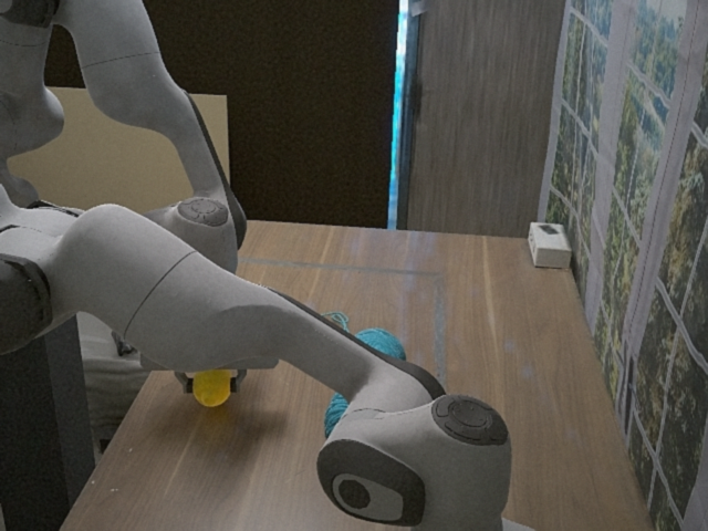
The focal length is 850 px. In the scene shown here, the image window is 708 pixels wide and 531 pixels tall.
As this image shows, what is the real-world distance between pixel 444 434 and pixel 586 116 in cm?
110.7

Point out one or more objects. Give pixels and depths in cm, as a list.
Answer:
- white box (549, 242): 178.9 cm

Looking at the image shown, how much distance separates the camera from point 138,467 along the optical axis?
1169 mm

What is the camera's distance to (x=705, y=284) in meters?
0.927

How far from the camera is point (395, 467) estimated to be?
2.507 feet

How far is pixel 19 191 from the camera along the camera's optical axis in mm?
1431

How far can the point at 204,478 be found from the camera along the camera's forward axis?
115.3cm

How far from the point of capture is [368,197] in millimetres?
3214

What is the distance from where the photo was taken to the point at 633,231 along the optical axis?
124.4 cm

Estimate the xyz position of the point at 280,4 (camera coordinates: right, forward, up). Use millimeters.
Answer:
(-252, 2923, 892)

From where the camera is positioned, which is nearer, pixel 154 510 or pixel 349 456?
pixel 349 456

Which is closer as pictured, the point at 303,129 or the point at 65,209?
the point at 65,209

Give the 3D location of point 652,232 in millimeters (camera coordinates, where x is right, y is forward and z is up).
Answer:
(398, 1138, 44)

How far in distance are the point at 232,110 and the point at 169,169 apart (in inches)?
12.44

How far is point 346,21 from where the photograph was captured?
2.940m

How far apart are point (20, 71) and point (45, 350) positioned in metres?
0.497

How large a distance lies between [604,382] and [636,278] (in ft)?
0.866

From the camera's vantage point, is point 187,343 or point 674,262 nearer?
point 187,343
